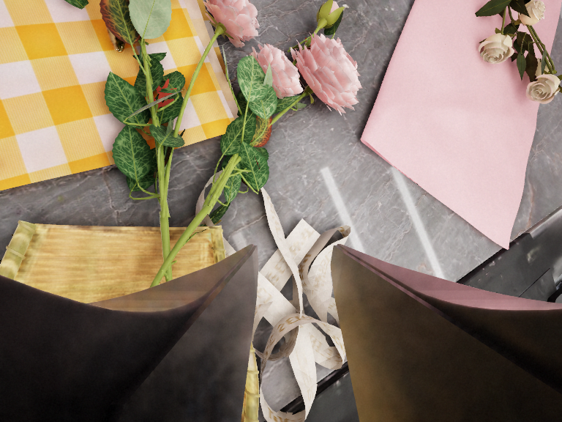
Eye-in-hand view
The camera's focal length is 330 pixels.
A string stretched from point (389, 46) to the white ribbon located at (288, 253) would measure 12 in.
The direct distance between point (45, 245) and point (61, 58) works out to 6 in.
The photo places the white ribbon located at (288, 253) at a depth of 11 in.
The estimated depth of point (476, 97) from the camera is 18 in.
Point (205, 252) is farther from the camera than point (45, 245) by 2 in.
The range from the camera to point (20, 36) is 9 in.
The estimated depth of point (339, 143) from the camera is 14 in.
